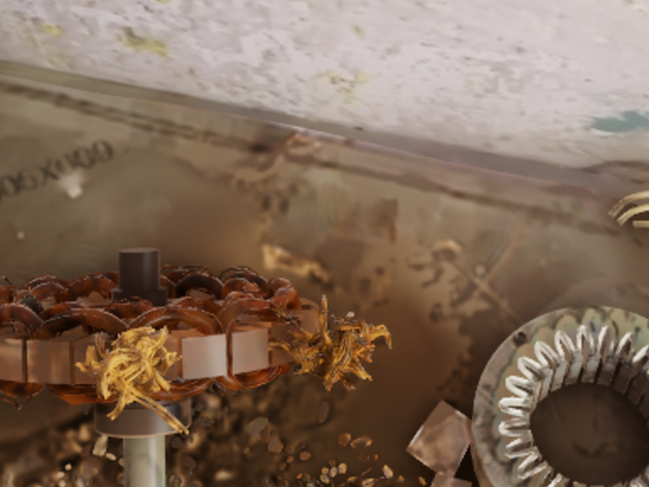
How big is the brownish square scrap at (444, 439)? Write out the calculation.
Physical span ≈ 2.5 cm
Opposite edges: (427, 466), (461, 414)
Apparent span = √((461 − 427)² + (466 − 414)²) = 62 px
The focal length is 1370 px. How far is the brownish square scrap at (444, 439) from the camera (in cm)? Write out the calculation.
Distance = focal length × physical span / apparent span = 1370 × 2.5 / 62 = 55.2 cm
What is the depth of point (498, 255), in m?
0.577
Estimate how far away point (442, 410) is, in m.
0.544
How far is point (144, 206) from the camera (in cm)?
58.3
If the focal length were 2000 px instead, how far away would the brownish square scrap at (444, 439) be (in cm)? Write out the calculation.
Distance = focal length × physical span / apparent span = 2000 × 2.5 / 62 = 80.6 cm
